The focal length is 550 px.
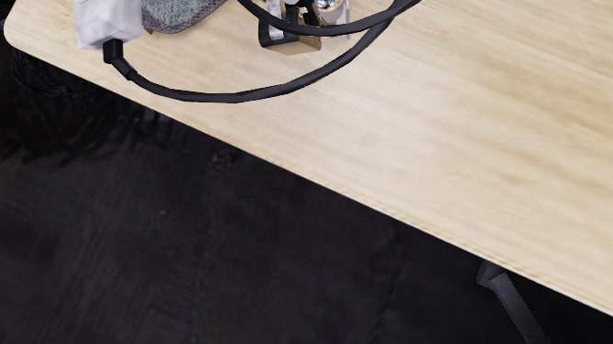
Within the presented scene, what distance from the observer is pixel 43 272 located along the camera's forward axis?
1.27m

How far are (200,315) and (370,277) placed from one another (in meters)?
0.39

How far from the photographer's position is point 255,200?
1247 mm

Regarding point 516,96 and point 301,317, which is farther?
point 301,317

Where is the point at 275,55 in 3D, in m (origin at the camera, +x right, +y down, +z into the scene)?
(-0.029, -0.110, 0.509)

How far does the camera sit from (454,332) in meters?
1.19

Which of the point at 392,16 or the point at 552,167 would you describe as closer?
the point at 392,16

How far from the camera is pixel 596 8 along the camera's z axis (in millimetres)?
488

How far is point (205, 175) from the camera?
4.139ft

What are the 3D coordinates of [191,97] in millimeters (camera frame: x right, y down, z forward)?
(-61, -39, 286)

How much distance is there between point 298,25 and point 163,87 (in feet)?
0.27

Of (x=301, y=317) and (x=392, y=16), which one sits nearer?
(x=392, y=16)

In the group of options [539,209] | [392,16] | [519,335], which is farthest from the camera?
[519,335]

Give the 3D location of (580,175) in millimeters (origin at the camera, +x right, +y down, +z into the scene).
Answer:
(241, 3, 478)

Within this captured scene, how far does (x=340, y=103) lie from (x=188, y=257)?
846 millimetres

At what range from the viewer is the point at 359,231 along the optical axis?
48.12 inches

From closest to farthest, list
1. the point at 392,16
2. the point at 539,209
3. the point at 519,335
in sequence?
the point at 392,16 → the point at 539,209 → the point at 519,335

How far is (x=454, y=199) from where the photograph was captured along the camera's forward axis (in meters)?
0.48

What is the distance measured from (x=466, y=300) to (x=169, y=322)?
65.7 centimetres

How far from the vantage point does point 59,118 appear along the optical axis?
130.2 cm

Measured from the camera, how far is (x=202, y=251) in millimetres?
1248

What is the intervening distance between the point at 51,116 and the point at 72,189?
7.28 inches

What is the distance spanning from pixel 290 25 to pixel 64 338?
3.965 feet
